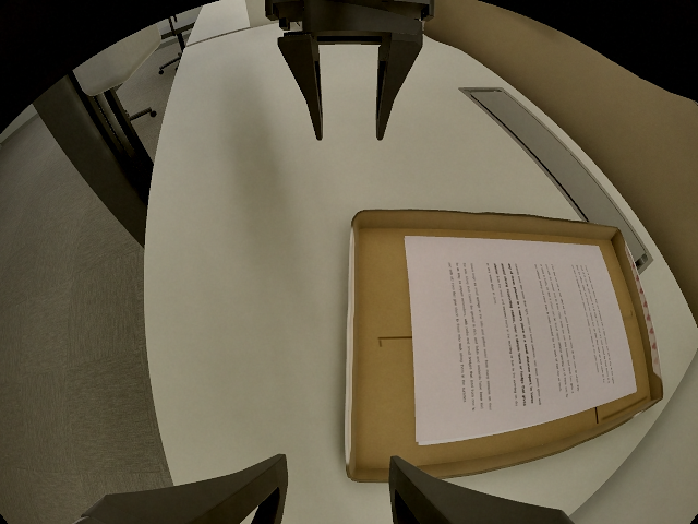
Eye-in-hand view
camera to the cardboard box lid located at (383,353) distance pls
0.260 metres

How far away does the grey metal grommet cover located at (608,215) sit from the point where this was shot?
0.363 metres

Depth estimate for point (241,173), please.
0.386 metres

Work out how far the white paper located at (541,301) is from the camera's viewpoint.
0.280 metres

Give the depth of point (171,371) relative to the camera.
0.252 metres

Camera-wise, point (96,178) or point (605,329), which is closer?
point (605,329)

Which one is closer up, point (669,231) or point (625,150)?
point (669,231)

